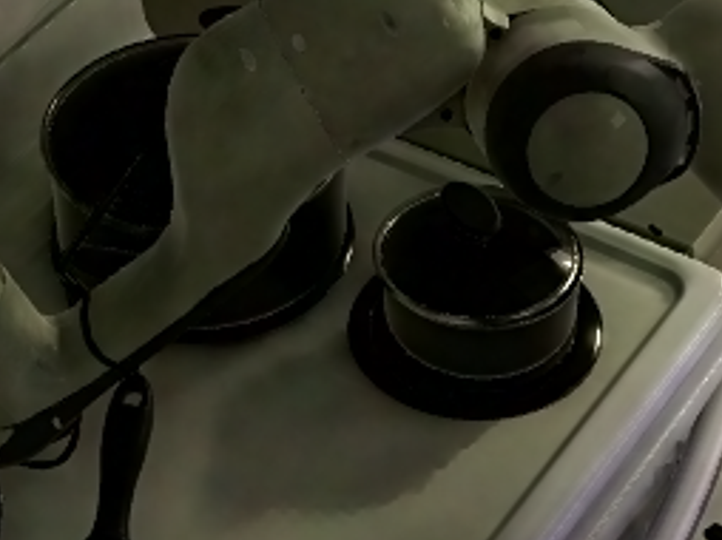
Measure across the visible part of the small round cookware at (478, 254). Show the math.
Real span ~ 14.9 cm
Endpoints: (372, 245), (576, 264)
Span in pixels = sqrt((576 - 372)**2 + (264 - 245)**2) = 205 px
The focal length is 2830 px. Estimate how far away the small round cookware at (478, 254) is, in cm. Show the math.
Distance = focal length * real span / span in pixels = 2830 * 14.9 / 205 = 205.7 cm
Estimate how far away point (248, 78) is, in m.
1.603
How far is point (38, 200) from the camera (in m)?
2.243
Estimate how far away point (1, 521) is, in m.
1.901
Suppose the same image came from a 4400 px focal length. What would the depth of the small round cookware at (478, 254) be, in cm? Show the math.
Distance = focal length * real span / span in pixels = 4400 * 14.9 / 205 = 319.8 cm
